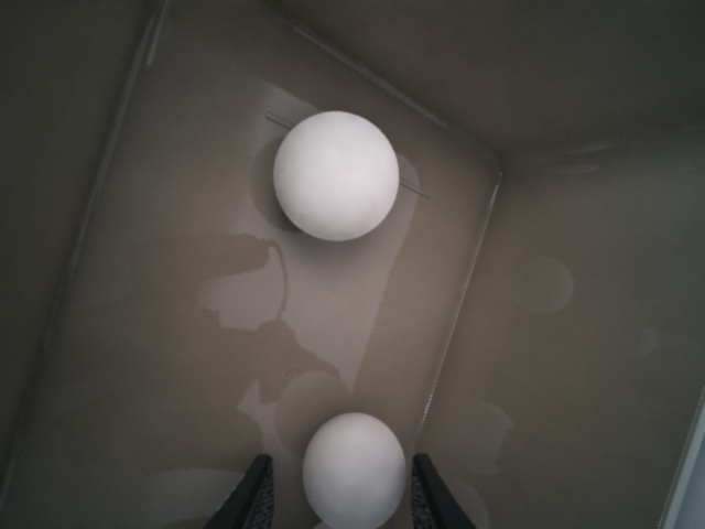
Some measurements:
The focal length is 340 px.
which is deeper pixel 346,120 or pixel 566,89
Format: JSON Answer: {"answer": "pixel 566,89"}
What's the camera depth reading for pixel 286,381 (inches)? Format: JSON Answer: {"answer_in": 5.4}
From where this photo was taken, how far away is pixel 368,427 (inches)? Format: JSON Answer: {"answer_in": 5.1}
